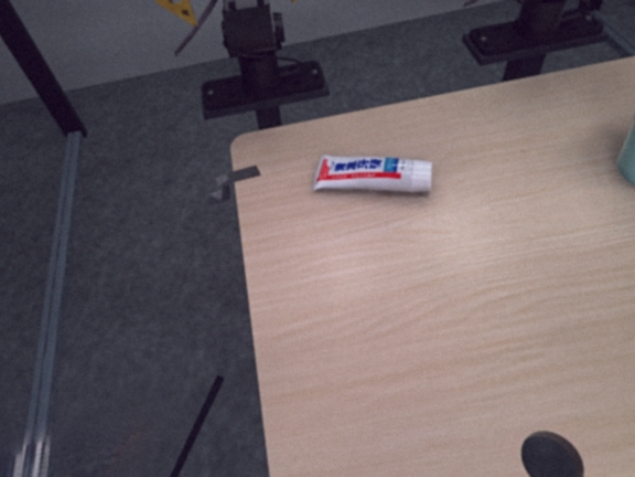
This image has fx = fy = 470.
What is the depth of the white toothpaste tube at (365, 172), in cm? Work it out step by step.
Real size ≈ 15.2 cm
Opposite edges: (316, 172), (432, 174)
Apparent size = √((432 - 316)² + (174 - 172)²) = 116 px
Depth = focal length × real size / apparent size = 470 × 15.2 / 116 = 61.6 cm
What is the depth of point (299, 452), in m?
0.447
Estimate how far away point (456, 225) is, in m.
0.581
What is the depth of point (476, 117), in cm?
69.2
